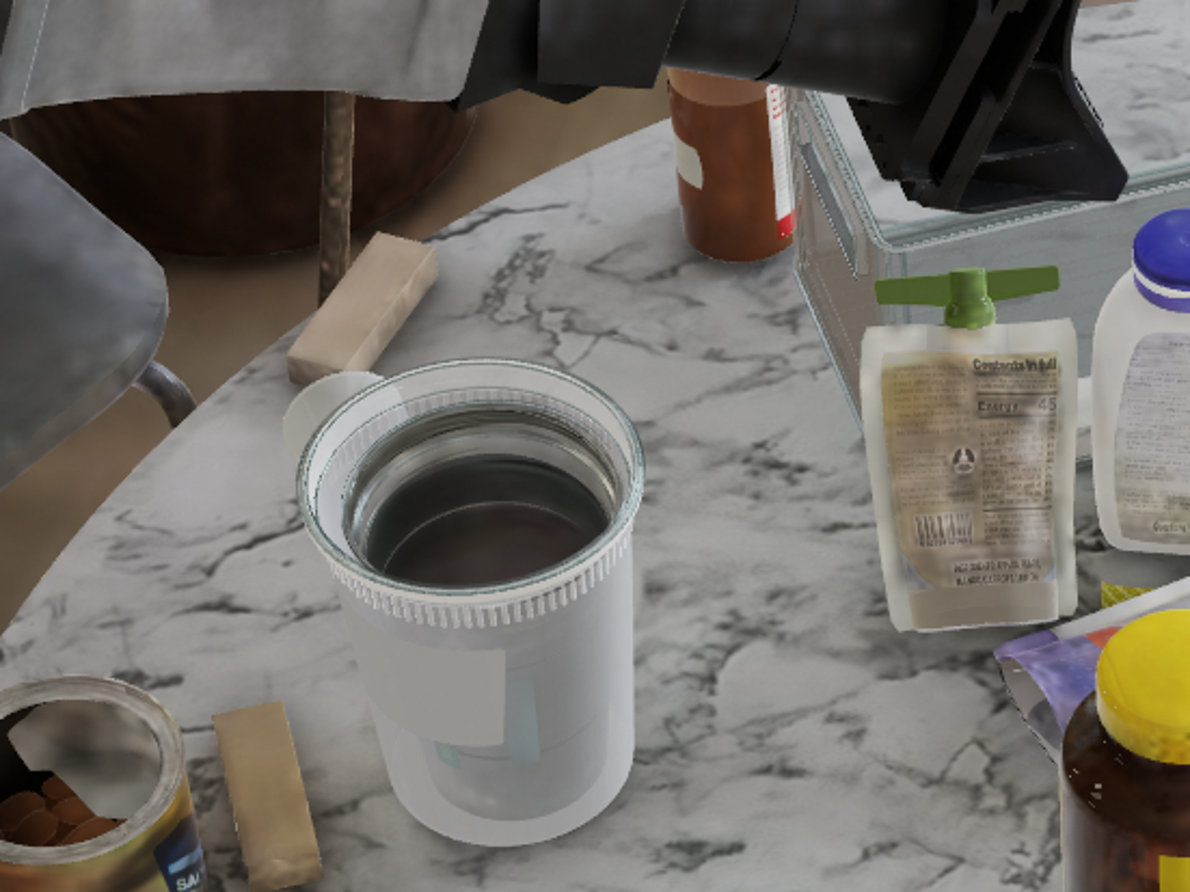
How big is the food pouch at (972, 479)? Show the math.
Real span ≈ 10.6 cm
Opposite edges: (967, 328), (978, 626)
Span in the image = sqrt((978 - 967)^2 + (626 - 328)^2) = 298 px
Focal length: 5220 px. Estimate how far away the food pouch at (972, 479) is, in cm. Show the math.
Depth = focal length * real span / span in the image = 5220 * 10.6 / 298 = 185.7 cm
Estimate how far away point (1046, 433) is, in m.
1.858
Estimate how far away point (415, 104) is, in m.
3.167
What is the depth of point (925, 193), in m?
1.764
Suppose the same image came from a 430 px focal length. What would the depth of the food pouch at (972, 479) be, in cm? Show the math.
Depth = focal length * real span / span in the image = 430 * 10.6 / 298 = 15.3 cm
